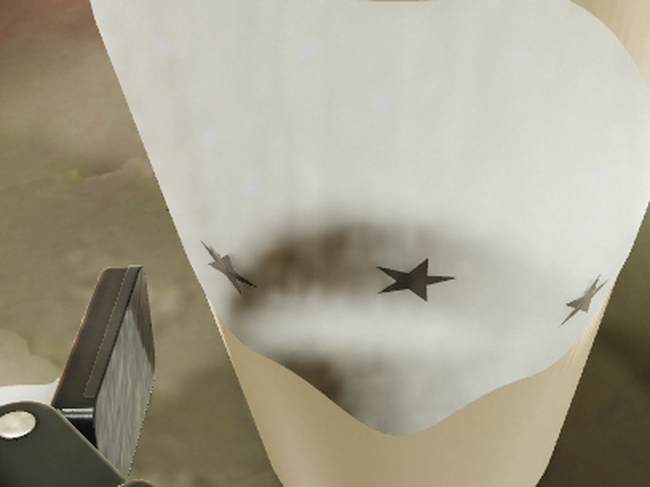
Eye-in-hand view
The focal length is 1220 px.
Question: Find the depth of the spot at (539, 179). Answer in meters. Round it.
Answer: Around 0.14m.

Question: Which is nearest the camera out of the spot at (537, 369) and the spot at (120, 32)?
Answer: The spot at (120, 32).

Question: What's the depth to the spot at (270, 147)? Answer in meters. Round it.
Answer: Around 0.13m.

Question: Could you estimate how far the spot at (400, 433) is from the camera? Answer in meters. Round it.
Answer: Around 0.19m.

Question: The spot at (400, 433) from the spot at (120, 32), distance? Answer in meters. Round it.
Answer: Around 0.08m.

